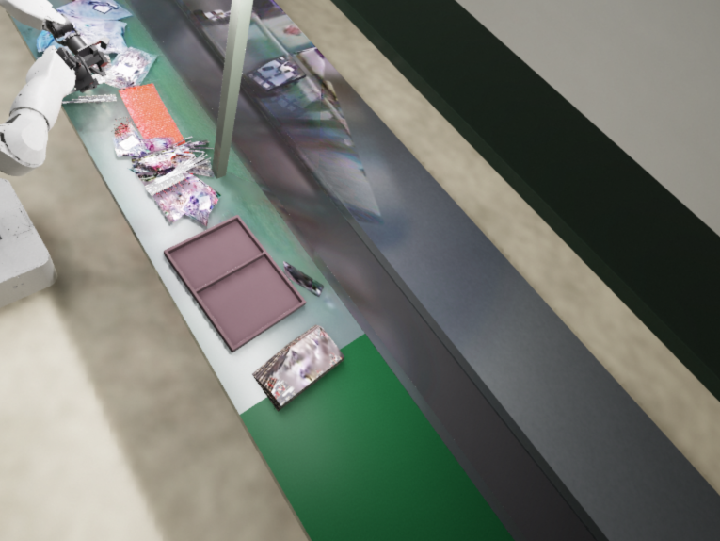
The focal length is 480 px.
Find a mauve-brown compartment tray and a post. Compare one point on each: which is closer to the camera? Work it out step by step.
Mauve-brown compartment tray: at (224, 289), depth ≈ 153.8 cm
Post: at (240, 23), depth ≈ 125.9 cm
Comparison: 125.9 < 153.8
Closer: post
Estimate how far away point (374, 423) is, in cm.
142.5
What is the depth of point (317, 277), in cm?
165.4
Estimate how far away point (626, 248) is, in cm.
83.9
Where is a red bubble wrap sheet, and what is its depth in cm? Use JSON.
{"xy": [153, 109], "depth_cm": 188.3}
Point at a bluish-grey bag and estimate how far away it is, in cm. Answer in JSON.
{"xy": [77, 8], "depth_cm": 209.4}
